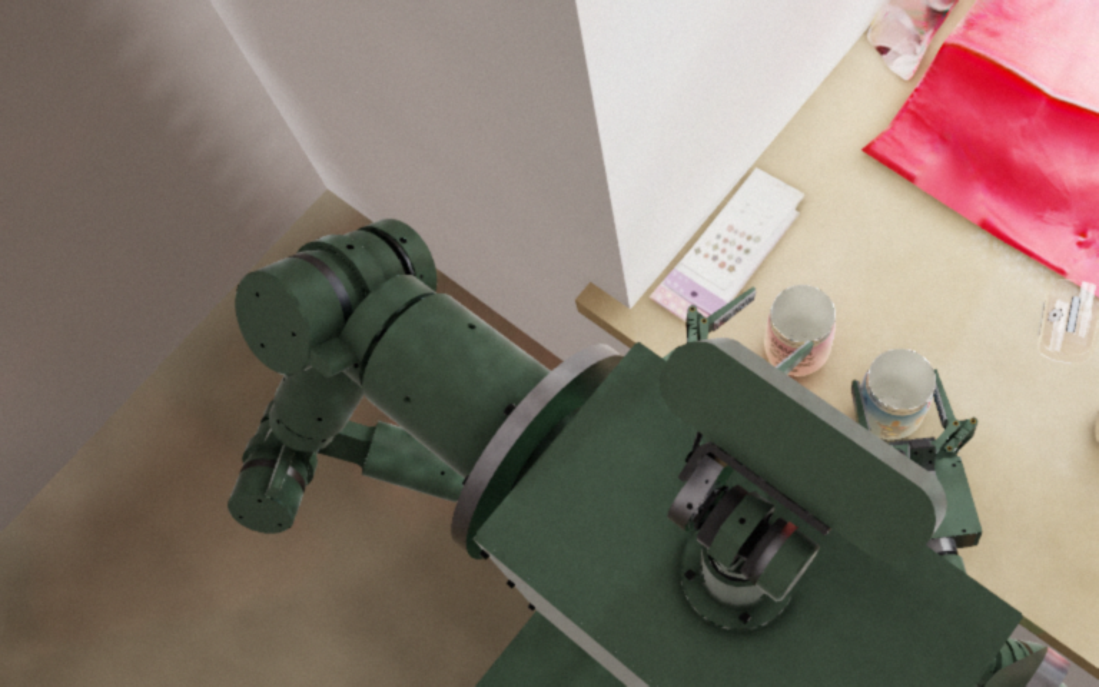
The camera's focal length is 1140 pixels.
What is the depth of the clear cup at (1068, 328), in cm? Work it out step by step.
True span: about 10.2 cm
Opposite edges: (1063, 361), (1076, 280)
Span in pixels = sqrt((1076 - 1063)^2 + (361 - 280)^2) = 82 px
Distance = focal length * true span / span in pixels = 1140 * 10.2 / 82 = 141.8 cm
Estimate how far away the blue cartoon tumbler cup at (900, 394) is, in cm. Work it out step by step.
True span: about 8.4 cm
Opposite edges: (863, 394), (932, 394)
Span in pixels = 932 - 863 = 69 px
Distance = focal length * true span / span in pixels = 1140 * 8.4 / 69 = 138.8 cm
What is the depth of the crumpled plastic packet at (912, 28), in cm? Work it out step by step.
True span: about 8.2 cm
Opposite edges: (882, 10), (931, 39)
Span in pixels = sqrt((931 - 882)^2 + (39 - 10)^2) = 57 px
Distance = focal length * true span / span in pixels = 1140 * 8.2 / 57 = 164.0 cm
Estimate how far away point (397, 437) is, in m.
1.237
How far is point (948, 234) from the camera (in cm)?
152.6
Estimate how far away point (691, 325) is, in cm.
131.6
